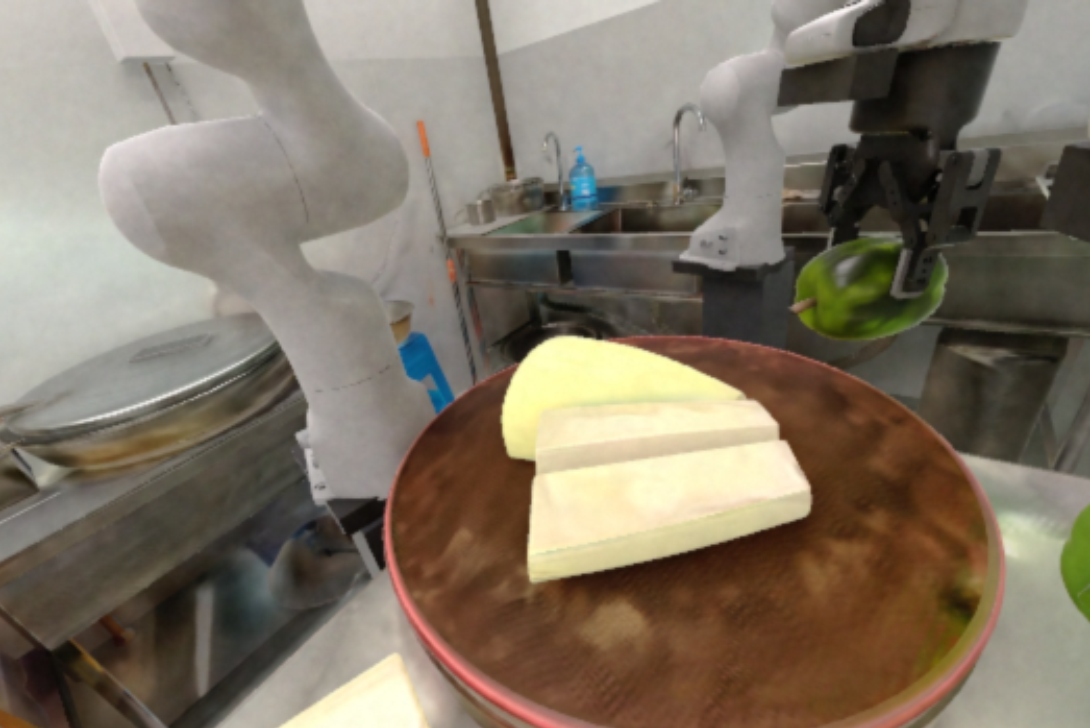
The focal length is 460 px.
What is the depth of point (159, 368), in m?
1.017
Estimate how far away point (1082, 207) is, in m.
0.138
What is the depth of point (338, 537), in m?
1.468
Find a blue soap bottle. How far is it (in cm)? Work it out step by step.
Location: (586, 184)
Edge pixels: (579, 146), (584, 210)
Size in the image = √((584 - 579)² + (210 - 146)²) = 64 px
Actual size ≈ 26.9 cm
Distance from the camera = focal length · actual size / size in the image = 460 · 26.9 / 64 = 193.3 cm
